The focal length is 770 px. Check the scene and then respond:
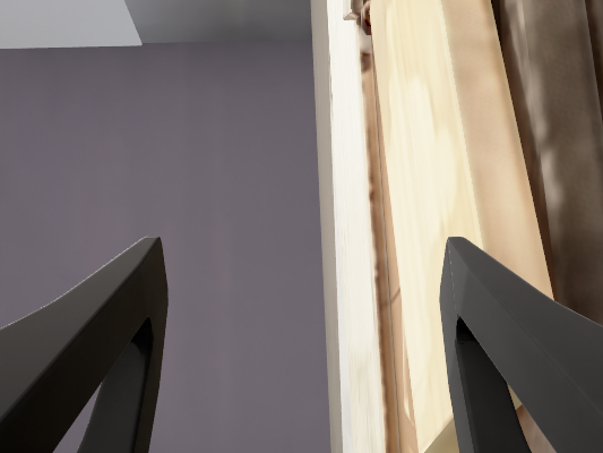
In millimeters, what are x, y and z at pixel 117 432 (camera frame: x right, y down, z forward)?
(-28, 31, 115)

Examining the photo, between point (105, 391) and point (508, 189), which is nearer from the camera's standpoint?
point (105, 391)

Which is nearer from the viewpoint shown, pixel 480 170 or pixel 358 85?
pixel 480 170

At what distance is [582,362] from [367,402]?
507 millimetres

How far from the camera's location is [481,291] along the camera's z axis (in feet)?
0.352

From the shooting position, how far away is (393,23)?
34.9cm

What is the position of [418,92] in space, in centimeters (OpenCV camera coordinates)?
(4.5, -5.1, 29.3)

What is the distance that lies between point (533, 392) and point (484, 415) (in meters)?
0.031

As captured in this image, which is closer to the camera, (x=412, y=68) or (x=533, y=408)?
(x=533, y=408)

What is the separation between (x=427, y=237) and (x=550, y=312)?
0.190 metres

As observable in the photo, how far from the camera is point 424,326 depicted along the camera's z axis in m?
0.293

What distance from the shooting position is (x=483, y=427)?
0.116 metres

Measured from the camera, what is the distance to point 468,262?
115mm

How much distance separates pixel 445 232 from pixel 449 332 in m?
0.128

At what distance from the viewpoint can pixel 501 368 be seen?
3.90 inches

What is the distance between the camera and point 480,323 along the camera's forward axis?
0.355 ft

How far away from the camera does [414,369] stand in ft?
1.045

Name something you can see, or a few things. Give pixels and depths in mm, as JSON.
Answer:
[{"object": "light wooden panel", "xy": [364, 256], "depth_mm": 560}]
